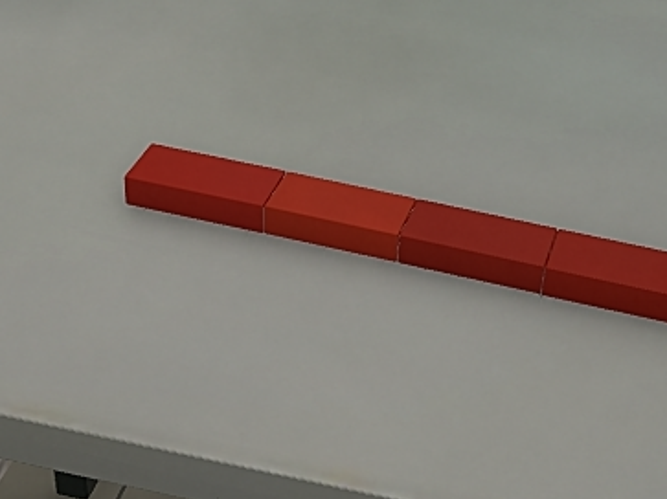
- Assess if pixel (107, 404) is at a larger distance from the camera than pixel (138, 61).
- no
- Give the depth of the dark red block at (497, 254) relative to the camera. Use mm.
- Close to 529 millimetres.
- Is pixel (410, 439) at less than 300 millimetres from the camera?
- no
- If you measured straight from pixel (107, 404) to pixel (410, 439) with a ruler, what would you get? Use mm.
- It comes to 102 millimetres.
- Looking at this photo, what's the depth of pixel (15, 349)? Use mm.
- Roughly 498 millimetres from the viewpoint.
- Range to pixel (383, 397)? Use mm.
- Roughly 483 millimetres from the viewpoint.
- Tell me the distance from the viewpoint to pixel (293, 133). Use mm.
- About 621 millimetres.
- Straight-line distance, the dark red block at (497, 254) to pixel (138, 61)? Use mm.
- Around 225 millimetres.
